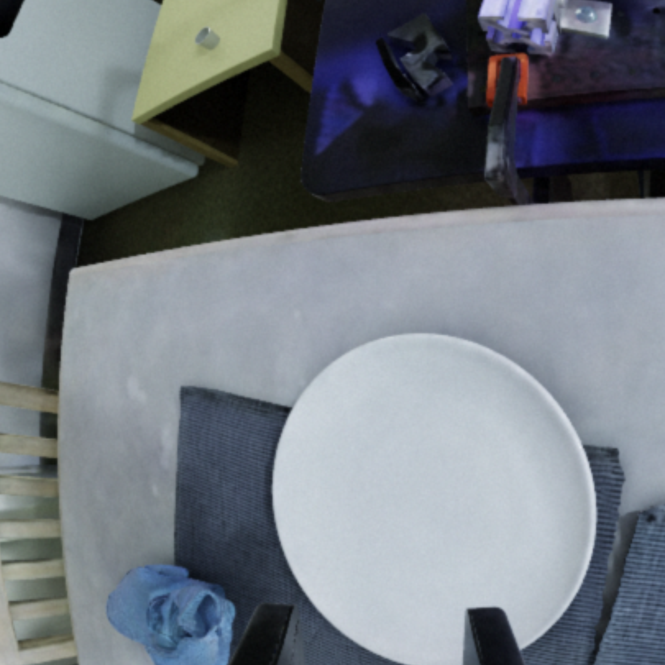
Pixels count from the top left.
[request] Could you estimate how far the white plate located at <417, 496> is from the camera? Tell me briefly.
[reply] Maybe 28.0 centimetres.
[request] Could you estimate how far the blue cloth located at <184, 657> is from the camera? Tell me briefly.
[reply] Maybe 32.8 centimetres.
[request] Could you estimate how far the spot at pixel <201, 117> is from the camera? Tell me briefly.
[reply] Maybe 137.7 centimetres.
